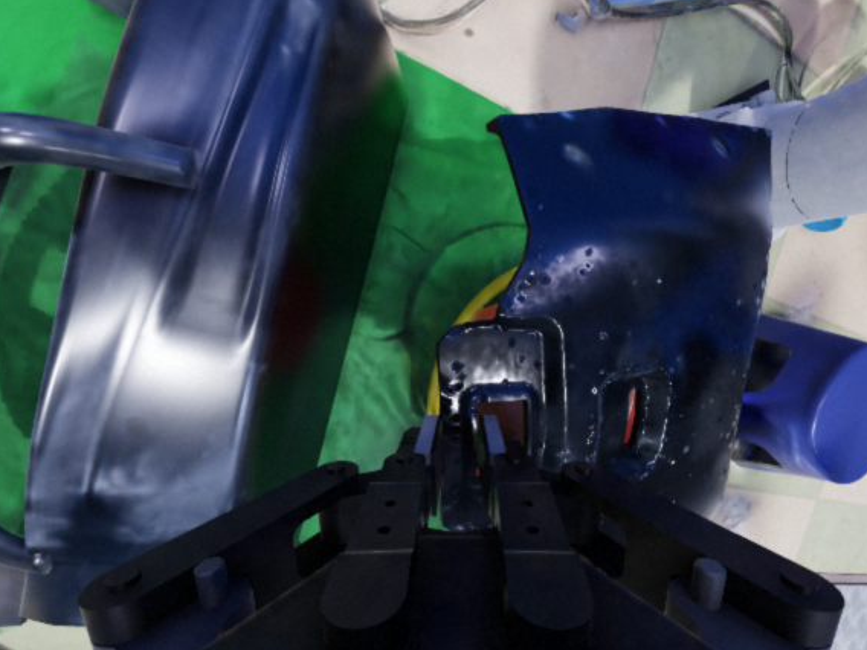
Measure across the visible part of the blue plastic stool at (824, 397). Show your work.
Actual span ≈ 18.4 cm
Endpoints: (808, 477), (838, 334)
Span in pixels = √((838 − 808)² + (477 − 334)²) = 146 px
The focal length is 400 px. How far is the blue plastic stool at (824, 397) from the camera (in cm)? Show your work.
Depth = focal length × actual span ÷ span in pixels = 400 × 18.4 ÷ 146 = 50.4 cm
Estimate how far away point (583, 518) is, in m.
0.105
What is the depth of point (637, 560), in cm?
9.0
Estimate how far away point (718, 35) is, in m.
0.483
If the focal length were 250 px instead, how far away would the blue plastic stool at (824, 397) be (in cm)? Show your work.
Depth = focal length × actual span ÷ span in pixels = 250 × 18.4 ÷ 146 = 31.5 cm
